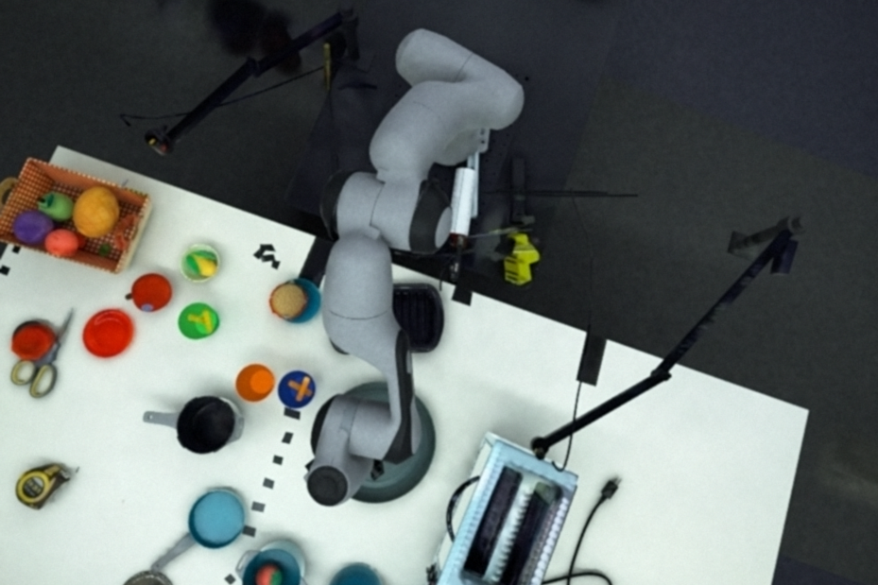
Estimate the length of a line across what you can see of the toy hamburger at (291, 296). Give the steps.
Actual size: about 8.4 cm
Opposite edges: (275, 313), (301, 287)
Size in the image = sqrt((301 - 275)^2 + (313 - 287)^2) = 37 px
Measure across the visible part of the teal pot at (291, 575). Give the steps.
Actual size: about 11.9 cm
Opposite edges: (242, 581), (304, 572)
Size in the image = sqrt((304 - 242)^2 + (581 - 572)^2) = 63 px
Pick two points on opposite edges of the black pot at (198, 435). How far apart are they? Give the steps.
Actual size: about 11.0 cm
Opposite edges: (188, 401), (203, 454)
Size in the image = sqrt((203 - 188)^2 + (454 - 401)^2) = 55 px
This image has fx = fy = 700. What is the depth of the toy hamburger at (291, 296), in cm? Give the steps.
Distance from the camera = focal length * actual size / size in the image = 700 * 8.4 / 37 = 158.9 cm
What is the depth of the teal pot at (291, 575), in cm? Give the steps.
Distance from the camera = focal length * actual size / size in the image = 700 * 11.9 / 63 = 132.2 cm
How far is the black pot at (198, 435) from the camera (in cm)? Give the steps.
Distance from the camera = focal length * actual size / size in the image = 700 * 11.0 / 55 = 140.0 cm
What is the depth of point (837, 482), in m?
2.42
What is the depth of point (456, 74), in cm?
127.0
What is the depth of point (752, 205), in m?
2.59
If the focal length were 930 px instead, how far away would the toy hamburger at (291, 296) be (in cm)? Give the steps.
Distance from the camera = focal length * actual size / size in the image = 930 * 8.4 / 37 = 211.1 cm
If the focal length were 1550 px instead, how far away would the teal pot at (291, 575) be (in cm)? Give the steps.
Distance from the camera = focal length * actual size / size in the image = 1550 * 11.9 / 63 = 292.8 cm
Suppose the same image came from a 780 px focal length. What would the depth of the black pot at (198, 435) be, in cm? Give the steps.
Distance from the camera = focal length * actual size / size in the image = 780 * 11.0 / 55 = 156.0 cm
